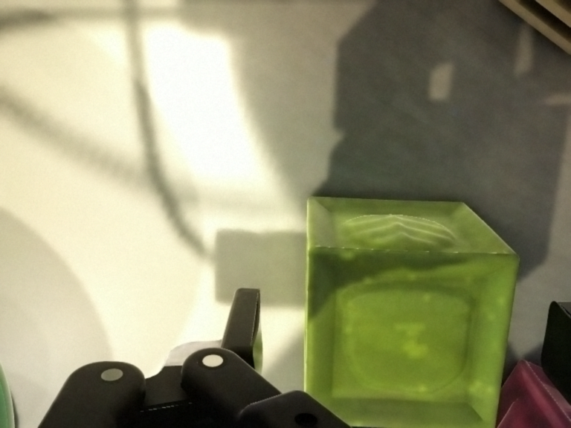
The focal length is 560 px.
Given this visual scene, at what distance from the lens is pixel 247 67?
18.4cm

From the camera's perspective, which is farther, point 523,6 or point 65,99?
point 65,99

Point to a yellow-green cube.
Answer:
[434,352]

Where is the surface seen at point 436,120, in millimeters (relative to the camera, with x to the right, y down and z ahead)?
(50, -31, 188)

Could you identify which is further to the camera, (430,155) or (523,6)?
(430,155)

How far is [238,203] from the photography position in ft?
0.65

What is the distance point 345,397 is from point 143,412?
74mm

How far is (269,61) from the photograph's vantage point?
0.601ft

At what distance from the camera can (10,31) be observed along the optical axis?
0.18 metres

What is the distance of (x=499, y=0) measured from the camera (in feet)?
0.57

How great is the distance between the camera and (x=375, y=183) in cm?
19.4

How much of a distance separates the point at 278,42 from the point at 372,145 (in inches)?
1.81

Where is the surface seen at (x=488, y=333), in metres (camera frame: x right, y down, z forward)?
(0.055, 0.032, 0.152)

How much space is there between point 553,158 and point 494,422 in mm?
90

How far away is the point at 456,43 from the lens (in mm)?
181

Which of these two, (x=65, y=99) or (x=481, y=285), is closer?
(x=481, y=285)

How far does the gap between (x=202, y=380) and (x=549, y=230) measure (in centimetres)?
14.5

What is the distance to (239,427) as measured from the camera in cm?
9.3
